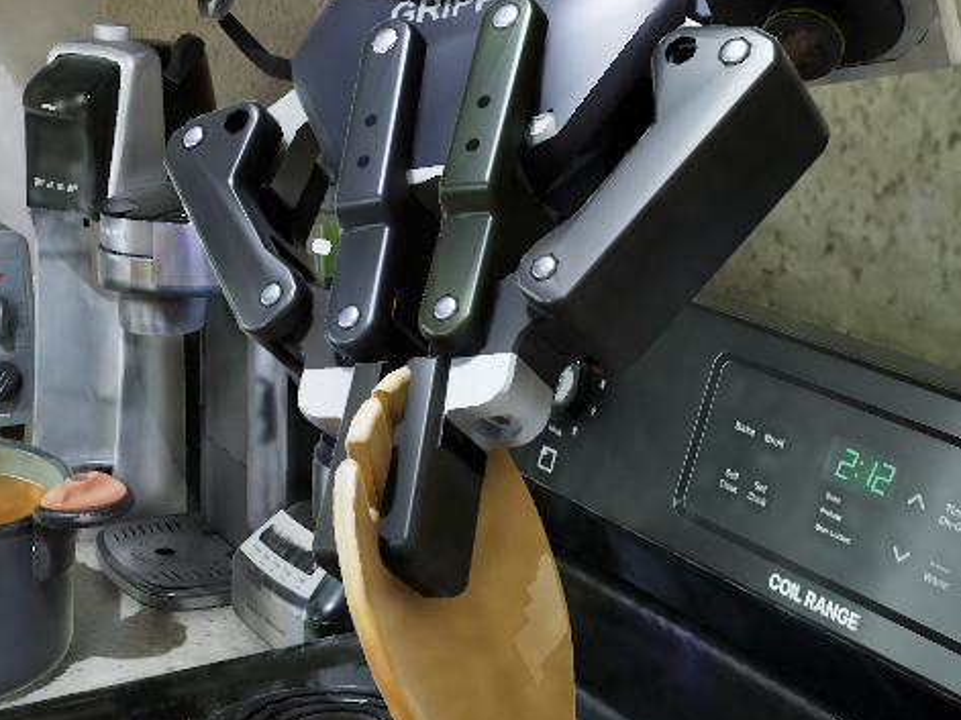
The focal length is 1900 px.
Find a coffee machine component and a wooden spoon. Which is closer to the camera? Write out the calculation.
Coffee machine component: at (166, 545), depth ≈ 156.3 cm
Wooden spoon: at (456, 698), depth ≈ 33.4 cm
Comparison: 33.4 < 156.3
Answer: wooden spoon
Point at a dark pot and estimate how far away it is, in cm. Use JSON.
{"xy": [15, 596], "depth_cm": 130.9}
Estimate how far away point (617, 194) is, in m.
0.316
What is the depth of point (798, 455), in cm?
101.8
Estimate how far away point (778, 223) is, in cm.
117.7
